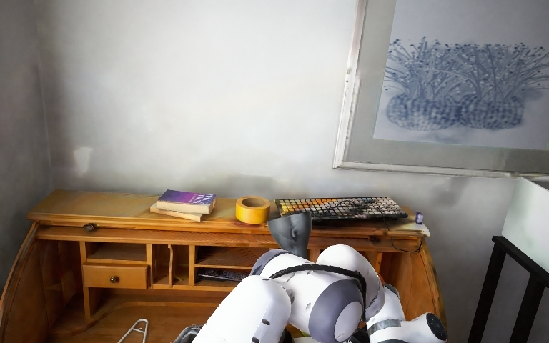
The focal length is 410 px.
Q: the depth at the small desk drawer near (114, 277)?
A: around 1.3 m
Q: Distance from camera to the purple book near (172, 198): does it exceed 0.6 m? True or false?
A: true
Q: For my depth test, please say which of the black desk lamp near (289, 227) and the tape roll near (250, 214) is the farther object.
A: the tape roll
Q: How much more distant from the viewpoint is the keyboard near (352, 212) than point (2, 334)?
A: around 0.3 m
